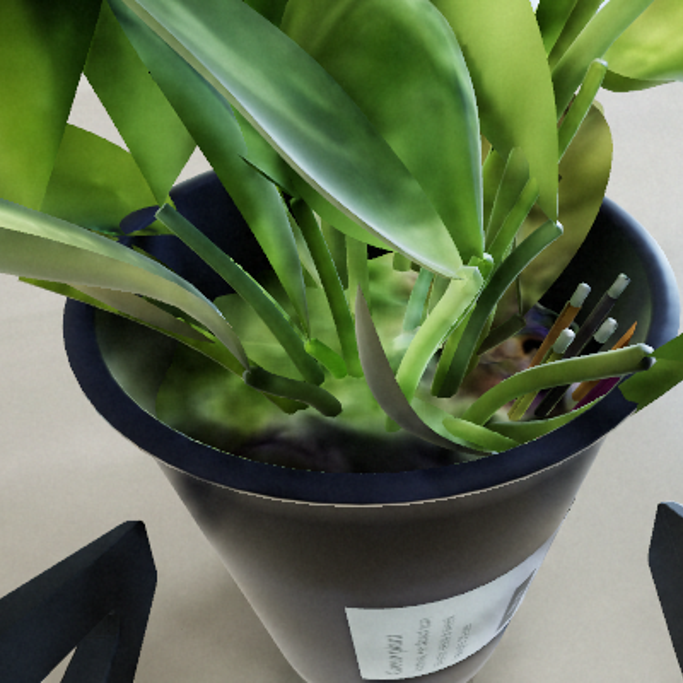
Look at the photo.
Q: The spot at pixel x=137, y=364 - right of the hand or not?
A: No
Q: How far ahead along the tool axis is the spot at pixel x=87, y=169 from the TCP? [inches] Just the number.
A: 1.3
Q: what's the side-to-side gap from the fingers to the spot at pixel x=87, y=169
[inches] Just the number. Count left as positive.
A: 2.2
